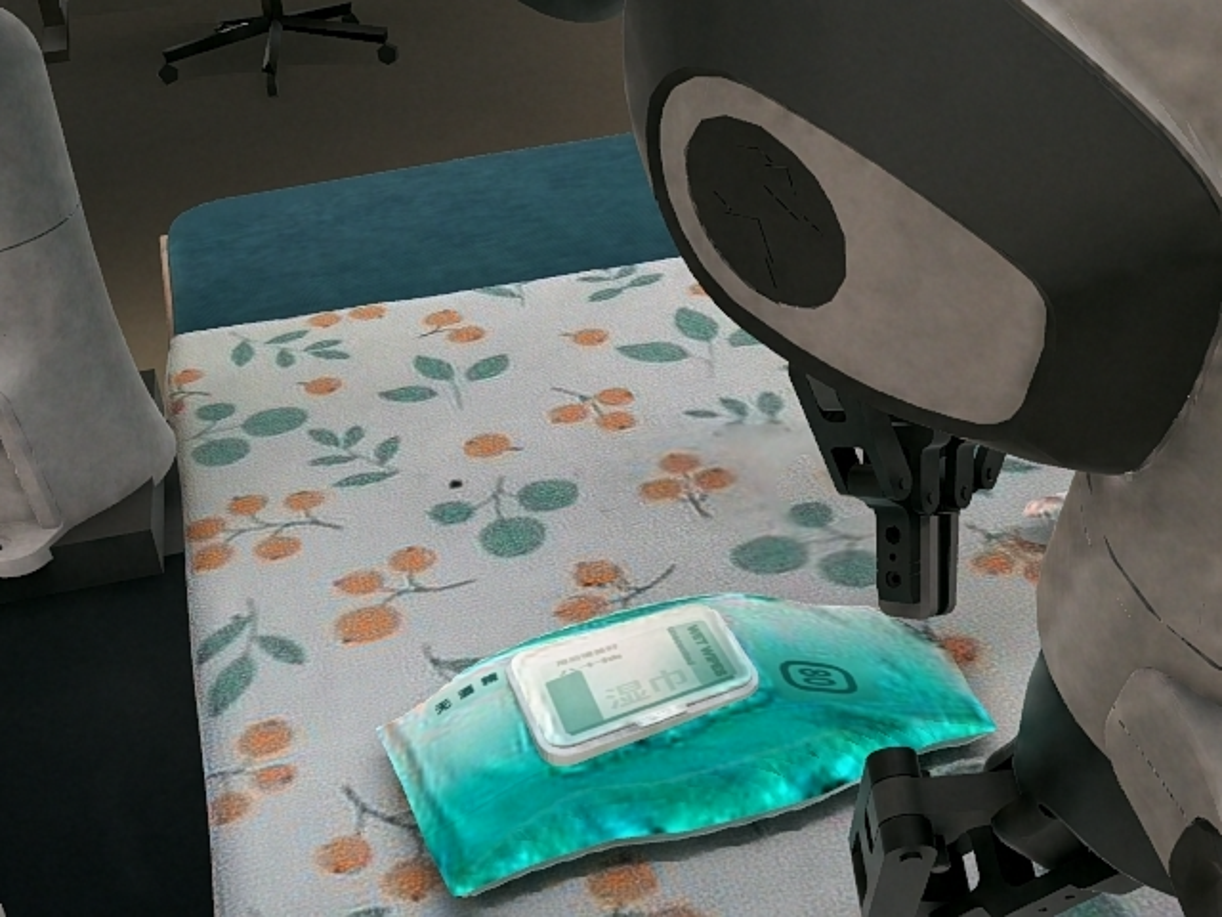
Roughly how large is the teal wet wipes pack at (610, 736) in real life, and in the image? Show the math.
True span ≈ 22.6 cm
Edges: (405, 790), (946, 648)
Apparent span = sqrt((946 - 405)^2 + (790 - 648)^2) = 559 px
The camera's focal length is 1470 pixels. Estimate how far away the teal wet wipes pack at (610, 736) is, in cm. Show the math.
Distance = focal length * true span / apparent span = 1470 * 22.6 / 559 = 59.4 cm
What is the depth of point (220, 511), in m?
0.75
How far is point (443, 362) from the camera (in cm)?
87.6
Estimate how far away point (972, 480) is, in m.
0.54
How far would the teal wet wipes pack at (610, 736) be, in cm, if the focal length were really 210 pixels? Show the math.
Distance = focal length * true span / apparent span = 210 * 22.6 / 559 = 8.5 cm
